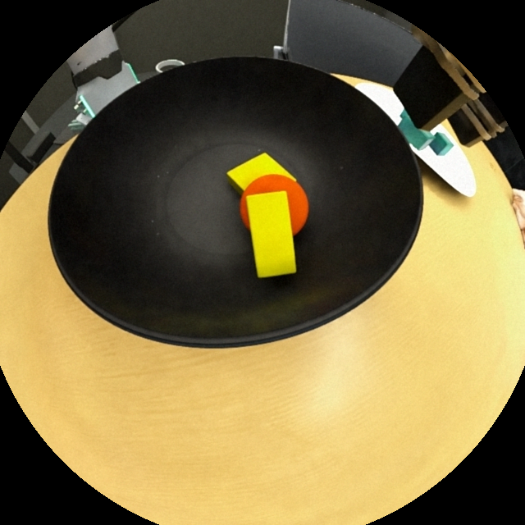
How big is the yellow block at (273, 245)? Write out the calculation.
Real span ≈ 3.2 cm
Opposite edges: (266, 193), (277, 275)
Apparent span = √((277 - 266)² + (275 - 193)²) = 83 px
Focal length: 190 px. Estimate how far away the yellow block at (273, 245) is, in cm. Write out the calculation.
Depth = focal length × real span / apparent span = 190 × 3.2 / 83 = 7.3 cm
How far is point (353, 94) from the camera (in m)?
0.08
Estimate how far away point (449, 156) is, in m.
0.17
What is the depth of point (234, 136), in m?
0.13
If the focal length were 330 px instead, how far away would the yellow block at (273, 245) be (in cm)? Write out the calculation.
Depth = focal length × real span / apparent span = 330 × 3.2 / 83 = 12.7 cm
